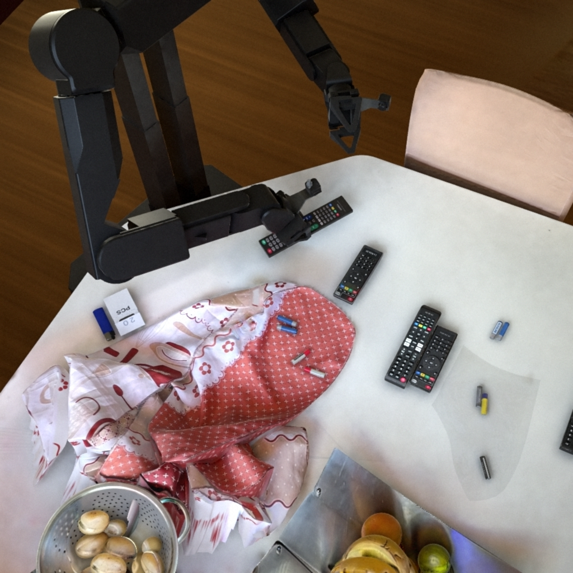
**How far away does the potato at (88,542) sit from the point where this was shot? A rough figure will do. Tell me briefly.**
Roughly 4ft from the viewpoint.

**How far away does the short black remote at (362,264) sit from the point where this was shot? A rough figure will do. Tell me briefly.**
Roughly 6ft from the viewpoint.

**How far away does the long black remote at (329,211) sit from the point where this was shot? A rough figure will do. Tell me briefly.**
Roughly 6ft from the viewpoint.

